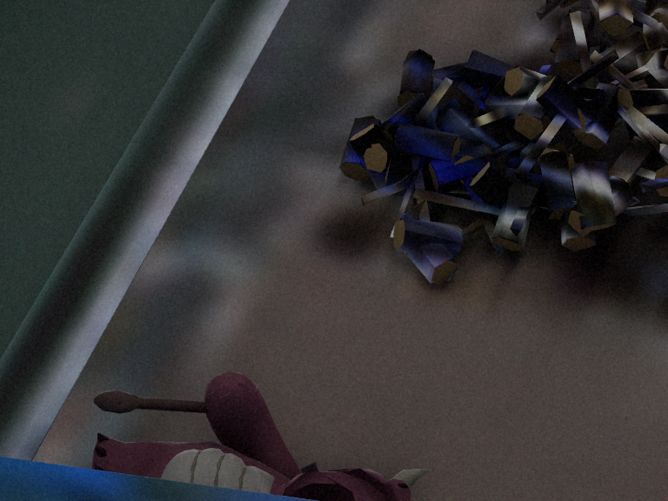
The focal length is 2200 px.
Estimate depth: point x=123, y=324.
577 mm.
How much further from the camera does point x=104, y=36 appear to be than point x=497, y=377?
128 mm.
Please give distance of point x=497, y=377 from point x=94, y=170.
148 mm.
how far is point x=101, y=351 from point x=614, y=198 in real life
138 mm.
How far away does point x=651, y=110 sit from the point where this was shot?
575 mm.
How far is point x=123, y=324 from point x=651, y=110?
149 mm.
